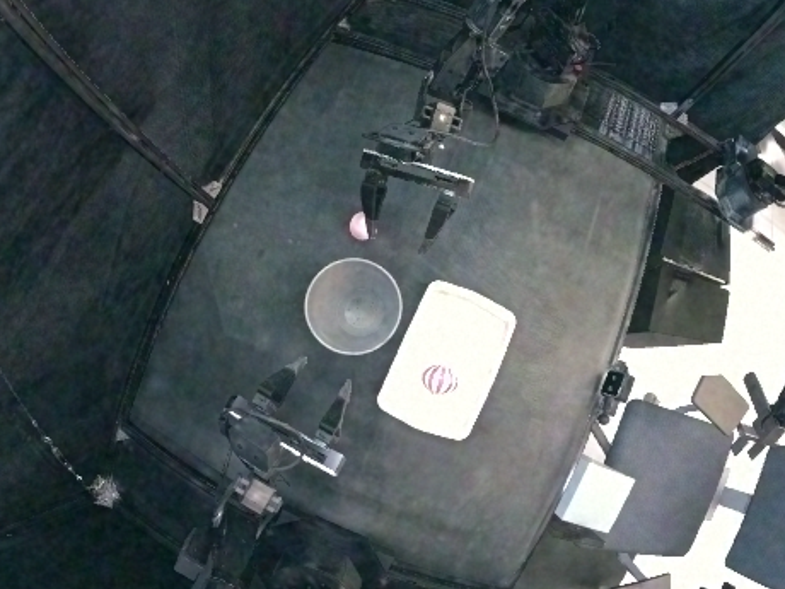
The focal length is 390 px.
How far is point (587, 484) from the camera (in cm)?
69.9
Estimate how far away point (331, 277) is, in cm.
52.5
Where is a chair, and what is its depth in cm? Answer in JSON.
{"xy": [690, 489], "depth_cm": 85.6}
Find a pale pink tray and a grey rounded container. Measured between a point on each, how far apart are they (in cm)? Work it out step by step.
Pale pink tray: at (461, 332), depth ~ 59.2 cm
Grey rounded container: at (371, 330), depth ~ 57.5 cm
Offset in the image plane ~ 13.7 cm
Depth offset = 59.2 - 57.5 = 1.7 cm
Straight-line distance = sqrt(offset in the image plane**2 + depth offset**2) = sqrt(13.7**2 + 1.7**2) = 13.8 cm
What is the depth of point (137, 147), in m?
0.358
